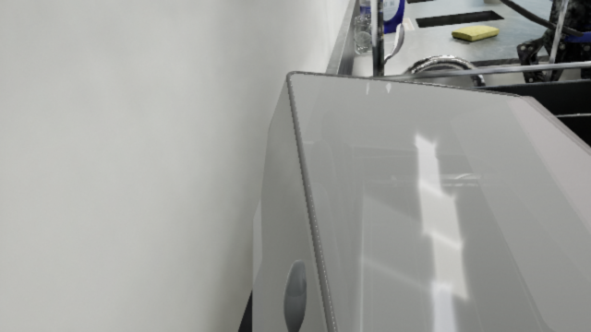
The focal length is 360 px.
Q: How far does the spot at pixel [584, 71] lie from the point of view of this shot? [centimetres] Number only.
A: 44.7
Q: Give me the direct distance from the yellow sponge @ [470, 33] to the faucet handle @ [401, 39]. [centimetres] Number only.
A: 31.1
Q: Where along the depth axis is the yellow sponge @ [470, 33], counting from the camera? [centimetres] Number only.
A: 88.6
